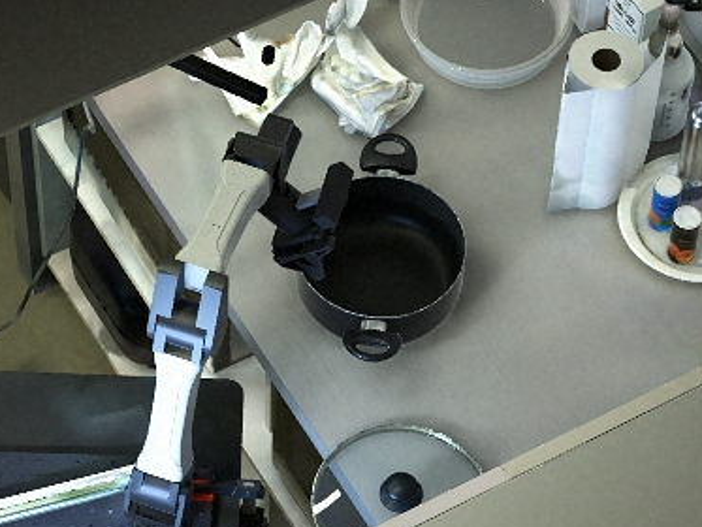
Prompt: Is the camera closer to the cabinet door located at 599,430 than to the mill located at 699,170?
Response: yep

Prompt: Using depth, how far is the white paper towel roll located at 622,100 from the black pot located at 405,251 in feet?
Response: I'd say 1.3 feet.

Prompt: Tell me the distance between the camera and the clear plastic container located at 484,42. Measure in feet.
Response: That's 16.1 feet.

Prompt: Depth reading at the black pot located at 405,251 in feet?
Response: Its depth is about 15.5 feet.

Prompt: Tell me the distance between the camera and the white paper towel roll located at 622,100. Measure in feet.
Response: Depth: 15.0 feet.

